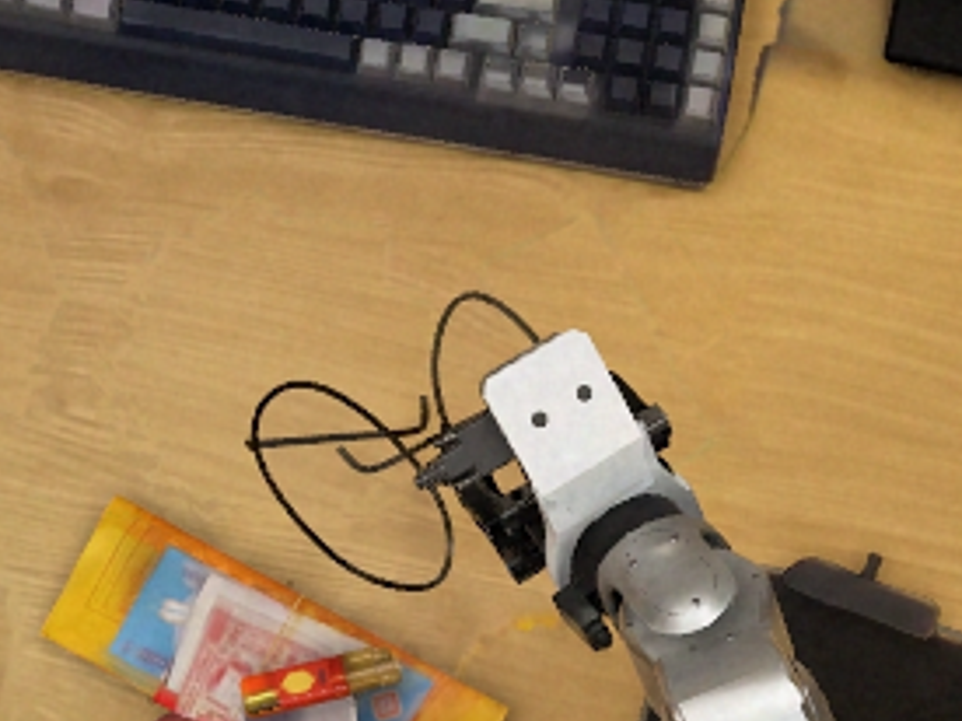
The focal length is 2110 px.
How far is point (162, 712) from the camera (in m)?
1.061
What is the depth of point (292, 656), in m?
1.049
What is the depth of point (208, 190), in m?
1.075
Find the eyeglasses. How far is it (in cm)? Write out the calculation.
Pixel: (348, 509)
Edge pixels: (262, 474), (440, 497)
Apparent size = sqrt((440 - 262)**2 + (497 - 474)**2) = 179 px
Actual size ~ 7.6 cm
Depth = focal length * actual size / apparent size = 2110 * 7.6 / 179 = 89.6 cm
